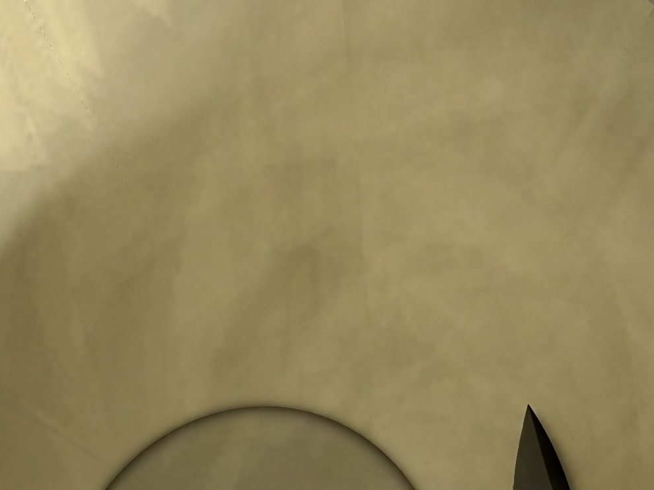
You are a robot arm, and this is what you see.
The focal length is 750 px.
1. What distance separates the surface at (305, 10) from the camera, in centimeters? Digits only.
8
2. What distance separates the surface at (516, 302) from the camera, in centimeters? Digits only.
8
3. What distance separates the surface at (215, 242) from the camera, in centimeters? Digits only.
10
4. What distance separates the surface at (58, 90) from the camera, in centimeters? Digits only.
8
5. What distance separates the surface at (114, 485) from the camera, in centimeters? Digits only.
13
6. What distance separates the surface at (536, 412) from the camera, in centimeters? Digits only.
8
